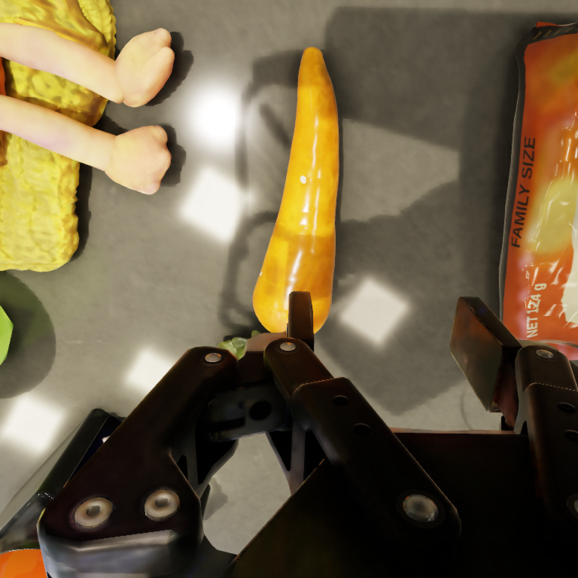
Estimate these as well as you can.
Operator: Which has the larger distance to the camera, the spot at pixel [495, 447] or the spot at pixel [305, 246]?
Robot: The spot at pixel [305, 246] sits farther back.
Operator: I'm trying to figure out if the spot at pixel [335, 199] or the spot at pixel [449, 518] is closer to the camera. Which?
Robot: It looks like the spot at pixel [449, 518] is nearer.
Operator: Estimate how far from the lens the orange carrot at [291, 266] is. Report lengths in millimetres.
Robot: Roughly 230 mm from the viewpoint.
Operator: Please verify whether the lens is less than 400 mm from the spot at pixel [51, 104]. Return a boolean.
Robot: True
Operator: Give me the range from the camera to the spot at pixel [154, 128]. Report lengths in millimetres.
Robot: Roughly 229 mm from the viewpoint.
